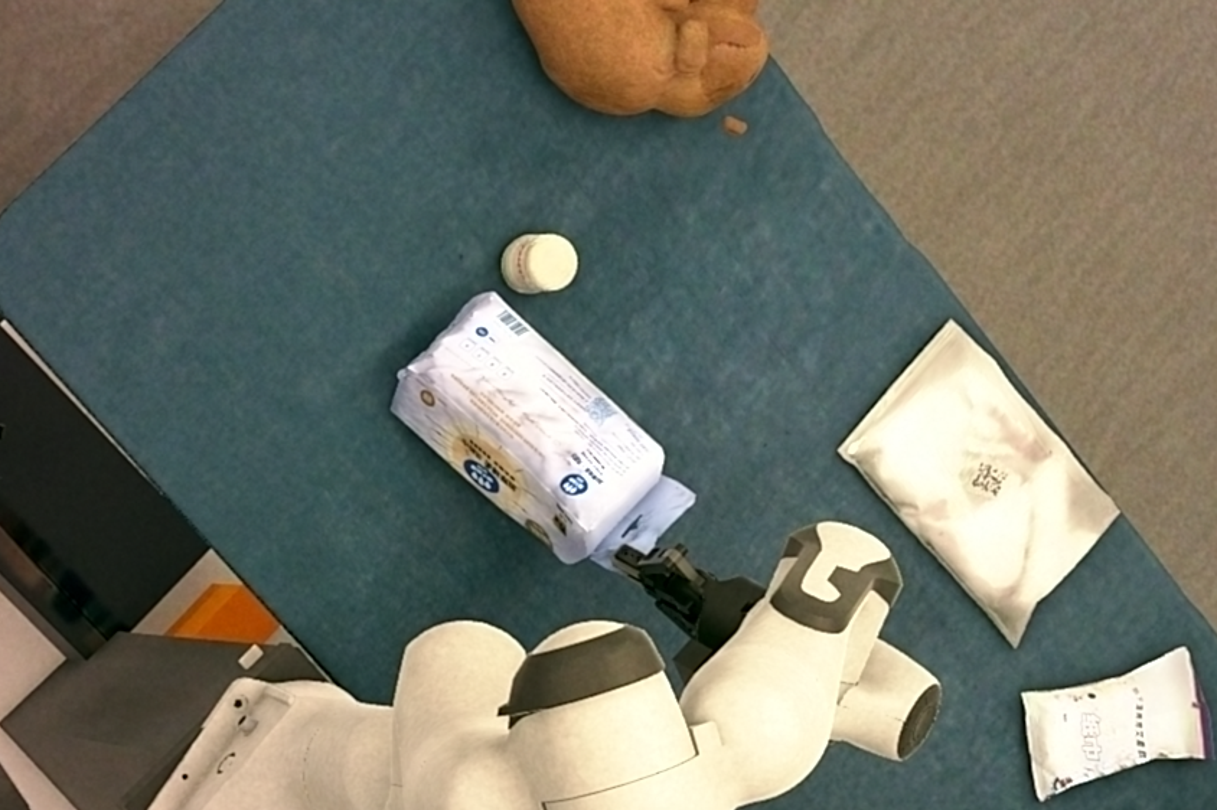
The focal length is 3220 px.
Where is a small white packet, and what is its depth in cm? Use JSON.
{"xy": [1126, 737], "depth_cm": 326.8}
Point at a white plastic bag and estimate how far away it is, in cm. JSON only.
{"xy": [955, 482], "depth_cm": 315.3}
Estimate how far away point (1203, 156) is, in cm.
429.3
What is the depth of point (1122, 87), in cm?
422.4
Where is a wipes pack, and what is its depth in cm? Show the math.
Location: (498, 399)
Edges: (489, 498), (594, 386)
Apparent size = √((594 - 489)² + (498 - 386)²) = 154 px
True size ≈ 13.8 cm
Distance = focal length × true size / apparent size = 3220 × 13.8 / 154 = 288.5 cm
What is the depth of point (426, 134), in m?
2.91
